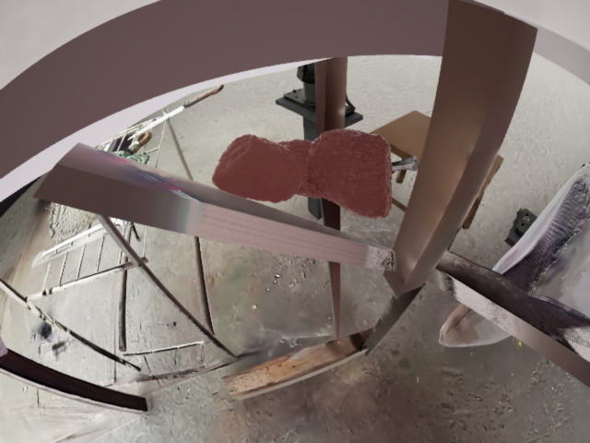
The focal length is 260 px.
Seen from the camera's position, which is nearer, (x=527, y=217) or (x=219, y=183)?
(x=219, y=183)

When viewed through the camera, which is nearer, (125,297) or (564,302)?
(564,302)

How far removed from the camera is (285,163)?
17.4 cm

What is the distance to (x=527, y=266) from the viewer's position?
0.148m

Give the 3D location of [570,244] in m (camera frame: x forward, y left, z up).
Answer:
(0.107, -0.185, -0.015)

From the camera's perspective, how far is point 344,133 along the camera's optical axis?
6.70 inches

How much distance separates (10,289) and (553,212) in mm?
656

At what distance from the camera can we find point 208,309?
550mm

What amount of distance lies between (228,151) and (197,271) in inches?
20.55

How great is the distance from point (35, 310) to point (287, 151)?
49.6cm

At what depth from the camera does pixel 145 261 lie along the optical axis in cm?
30.6

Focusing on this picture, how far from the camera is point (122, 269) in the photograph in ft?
0.983

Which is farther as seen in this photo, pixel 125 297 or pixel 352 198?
pixel 125 297

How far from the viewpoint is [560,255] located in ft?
0.379

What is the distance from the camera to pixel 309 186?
196 millimetres

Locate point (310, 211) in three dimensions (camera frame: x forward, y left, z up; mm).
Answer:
(904, -52, 33)

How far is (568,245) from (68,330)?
2.284ft
